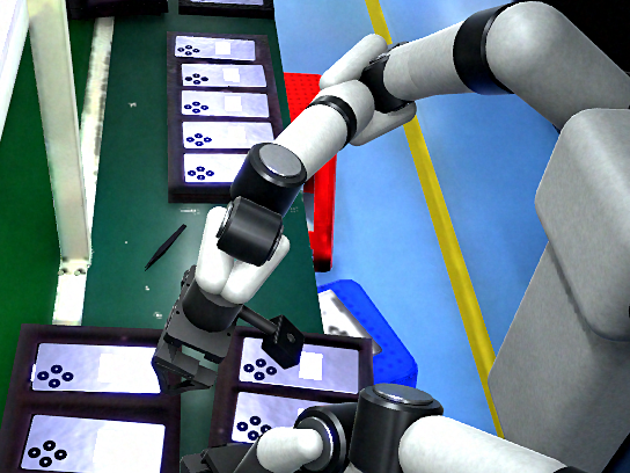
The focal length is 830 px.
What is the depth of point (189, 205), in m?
1.347
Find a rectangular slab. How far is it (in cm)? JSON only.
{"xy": [213, 189], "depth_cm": 135.0}
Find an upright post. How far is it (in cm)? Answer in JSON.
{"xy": [72, 219], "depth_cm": 115.4}
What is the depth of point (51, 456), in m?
0.968
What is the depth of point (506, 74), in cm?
78.5
